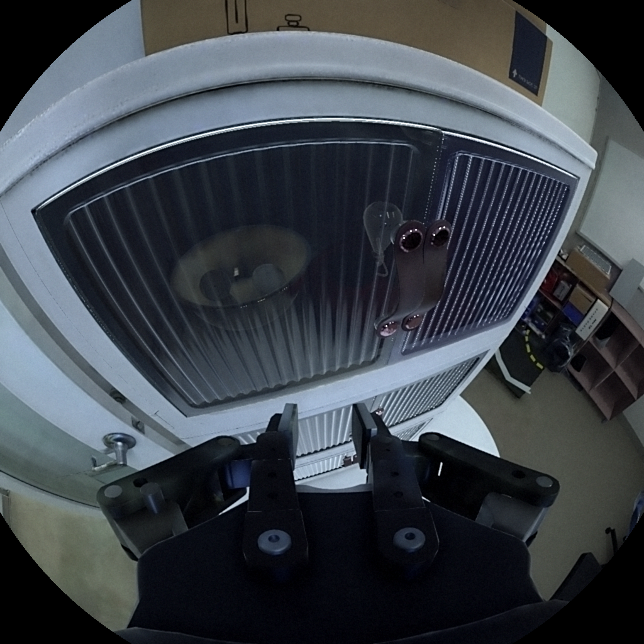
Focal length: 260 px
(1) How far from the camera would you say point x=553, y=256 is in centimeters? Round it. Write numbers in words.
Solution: Twenty-one centimetres.
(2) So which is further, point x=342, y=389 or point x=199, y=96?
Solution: Point x=342, y=389.
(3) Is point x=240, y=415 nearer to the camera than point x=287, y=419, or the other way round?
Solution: Point x=287, y=419.
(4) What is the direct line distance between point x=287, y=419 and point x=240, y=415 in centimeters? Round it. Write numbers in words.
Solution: Fourteen centimetres.
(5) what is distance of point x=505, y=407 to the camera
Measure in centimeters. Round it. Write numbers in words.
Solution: One hundred forty-six centimetres.
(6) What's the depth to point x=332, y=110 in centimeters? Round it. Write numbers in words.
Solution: Eight centimetres.
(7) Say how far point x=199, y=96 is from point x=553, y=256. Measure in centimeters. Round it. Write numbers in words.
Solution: Thirty-four centimetres.
